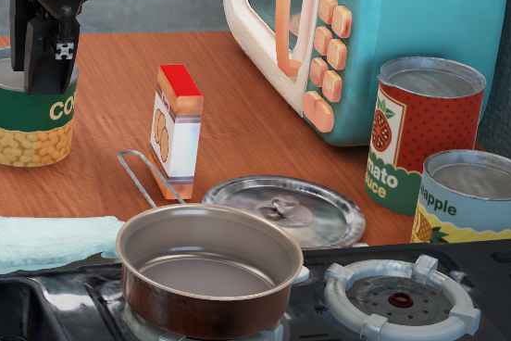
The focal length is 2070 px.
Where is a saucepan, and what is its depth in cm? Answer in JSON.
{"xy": [198, 243], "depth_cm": 112.0}
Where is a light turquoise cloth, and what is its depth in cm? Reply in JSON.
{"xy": [43, 236], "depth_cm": 121.8}
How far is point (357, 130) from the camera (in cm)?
134.6
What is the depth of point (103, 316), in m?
1.08
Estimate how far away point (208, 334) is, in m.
1.04
